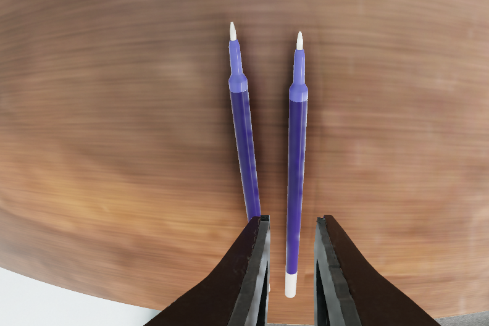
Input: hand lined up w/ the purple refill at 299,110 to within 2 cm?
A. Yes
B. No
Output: B
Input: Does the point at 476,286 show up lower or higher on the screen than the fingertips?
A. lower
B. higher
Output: A
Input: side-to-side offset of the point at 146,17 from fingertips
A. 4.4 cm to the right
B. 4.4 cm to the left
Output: B
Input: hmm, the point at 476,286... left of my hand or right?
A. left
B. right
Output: B
